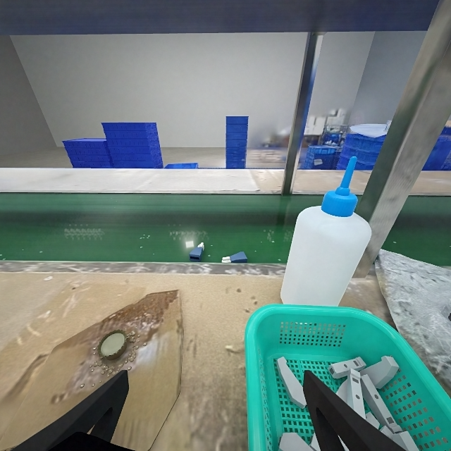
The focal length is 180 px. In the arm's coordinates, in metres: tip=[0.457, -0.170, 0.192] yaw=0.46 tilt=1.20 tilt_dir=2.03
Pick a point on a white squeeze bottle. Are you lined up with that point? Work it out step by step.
White squeeze bottle: at (337, 238)
Going straight down, the gripper lands at: (219, 436)
Offset right in the picture ≈ 0.114 m
Offset up in the picture ≈ 0.100 m
Picture right, in the arm's axes = (cos(yaw), sin(yaw)) = (cos(0.46), sin(0.46)) = (0.896, 0.444)
Picture up, in the arm's axes = (-sin(yaw), cos(yaw)) = (-0.444, 0.896)
Move = offset right × picture right + offset up × picture up = 0.114 × (0.896, 0.444) + 0.100 × (-0.444, 0.896) = (0.058, 0.140) m
Target = tip + move = (0.457, -0.170) + (0.058, 0.140) = (0.515, -0.030) m
Distance to move = √(0.058² + 0.140²) = 0.152 m
Lined up (within 0.02 m)? 0.152 ≥ 0.02, so no
